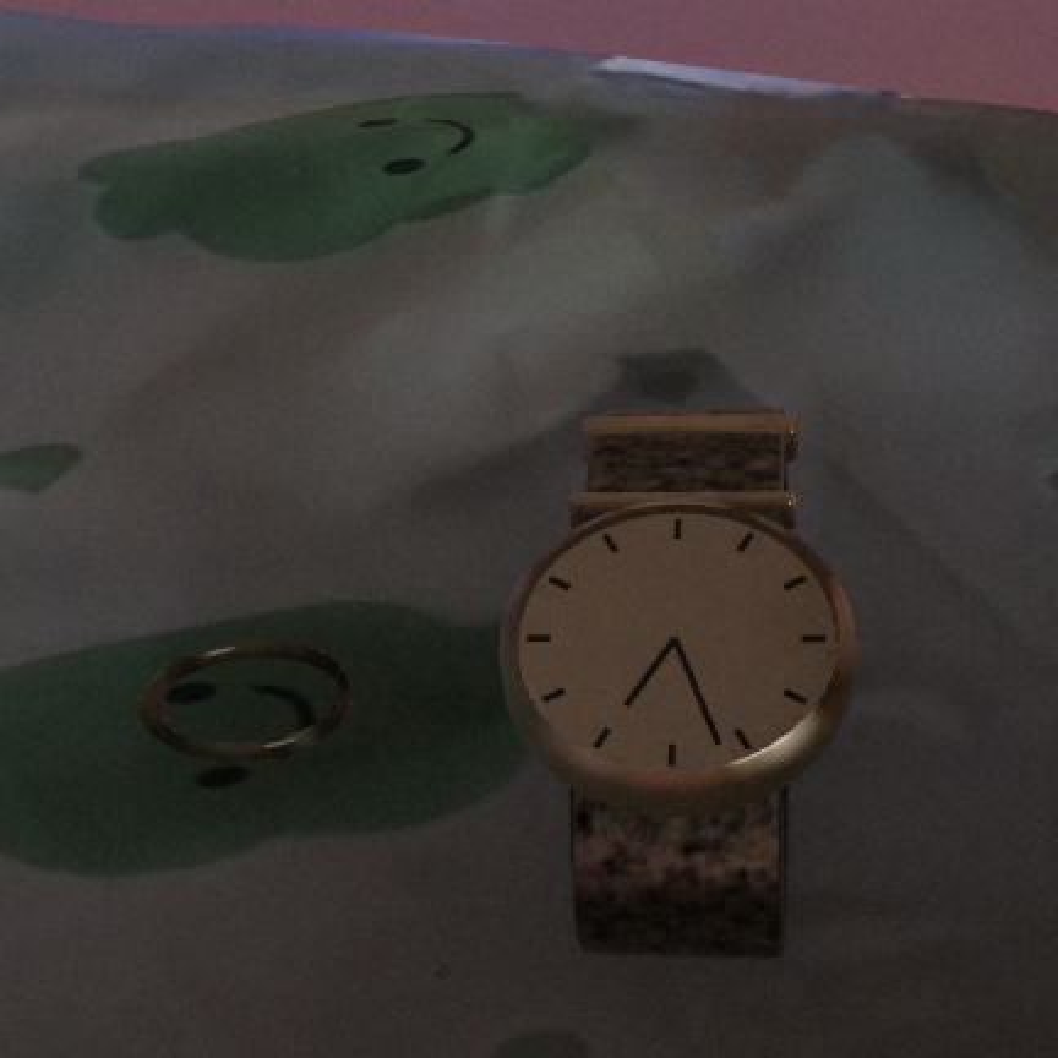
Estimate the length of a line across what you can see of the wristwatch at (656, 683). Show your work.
True size ≈ 2.6 cm
Edges: (502, 683), (854, 683)
Size in the image = 854 - 502 = 352 px
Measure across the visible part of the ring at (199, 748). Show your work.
True size ≈ 2.0 cm
Edges: (140, 701), (352, 701)
Size in the image = 352 - 140 = 212 px
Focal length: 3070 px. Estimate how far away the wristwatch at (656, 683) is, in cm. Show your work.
Depth = focal length × true size / size in the image = 3070 × 2.6 / 352 = 22.7 cm
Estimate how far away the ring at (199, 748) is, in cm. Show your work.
Depth = focal length × true size / size in the image = 3070 × 2.0 / 212 = 29.0 cm
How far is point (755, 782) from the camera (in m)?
0.23
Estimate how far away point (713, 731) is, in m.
0.23
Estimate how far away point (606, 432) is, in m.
0.26
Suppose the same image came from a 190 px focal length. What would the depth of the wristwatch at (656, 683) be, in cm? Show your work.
Depth = focal length × true size / size in the image = 190 × 2.6 / 352 = 1.4 cm
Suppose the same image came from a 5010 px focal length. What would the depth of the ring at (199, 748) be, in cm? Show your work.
Depth = focal length × true size / size in the image = 5010 × 2.0 / 212 = 47.3 cm
